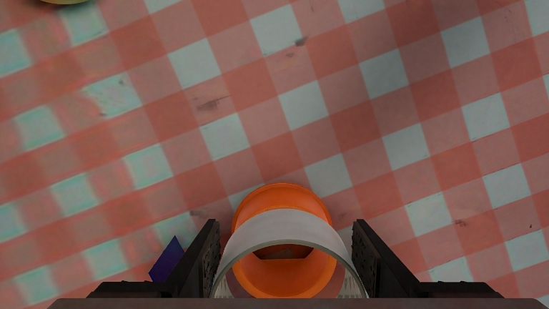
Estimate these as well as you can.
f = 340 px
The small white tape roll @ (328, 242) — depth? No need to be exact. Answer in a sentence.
The depth of the small white tape roll @ (328, 242) is 17 centimeters.
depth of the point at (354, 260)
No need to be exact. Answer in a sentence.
The z-distance from the camera to the point at (354, 260) is 19 centimeters.
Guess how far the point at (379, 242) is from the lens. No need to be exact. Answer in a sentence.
From where the picture was taken, the point at (379, 242) is about 16 centimeters away.
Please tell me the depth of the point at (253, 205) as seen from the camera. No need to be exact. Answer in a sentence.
The camera depth at the point at (253, 205) is 24 centimeters.
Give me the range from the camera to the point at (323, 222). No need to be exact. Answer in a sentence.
The range from the camera to the point at (323, 222) is 20 centimeters.
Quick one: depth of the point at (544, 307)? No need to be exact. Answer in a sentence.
The point at (544, 307) appears at a camera distance of 10 centimeters.
